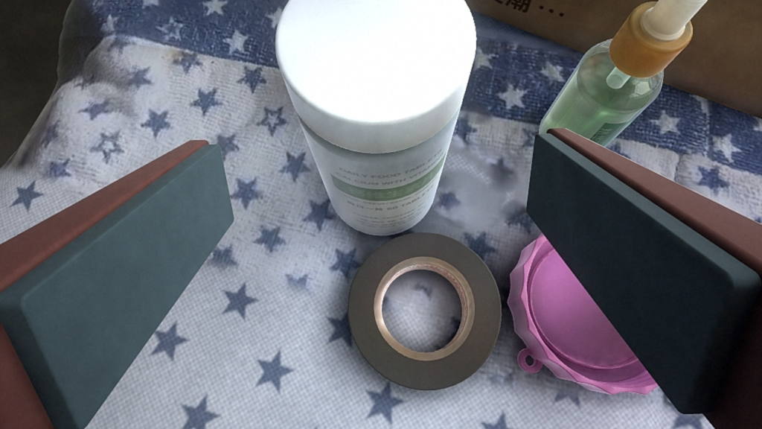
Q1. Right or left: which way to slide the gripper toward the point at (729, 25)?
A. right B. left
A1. A

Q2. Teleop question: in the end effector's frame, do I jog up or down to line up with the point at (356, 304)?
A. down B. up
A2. A

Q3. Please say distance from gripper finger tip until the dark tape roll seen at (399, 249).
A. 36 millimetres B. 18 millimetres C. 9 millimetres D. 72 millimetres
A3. D

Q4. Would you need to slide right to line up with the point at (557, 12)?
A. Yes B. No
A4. A

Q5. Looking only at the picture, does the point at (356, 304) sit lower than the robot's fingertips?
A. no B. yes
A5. B

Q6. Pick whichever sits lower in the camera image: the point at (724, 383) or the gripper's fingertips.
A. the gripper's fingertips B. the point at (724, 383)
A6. B

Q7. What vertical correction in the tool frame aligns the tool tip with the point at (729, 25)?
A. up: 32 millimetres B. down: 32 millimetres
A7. A

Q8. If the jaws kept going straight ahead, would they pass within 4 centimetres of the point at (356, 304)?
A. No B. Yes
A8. A

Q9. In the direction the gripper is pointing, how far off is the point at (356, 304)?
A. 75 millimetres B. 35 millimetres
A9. B

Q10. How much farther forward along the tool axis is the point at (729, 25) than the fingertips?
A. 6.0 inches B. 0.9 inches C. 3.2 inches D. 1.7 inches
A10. C

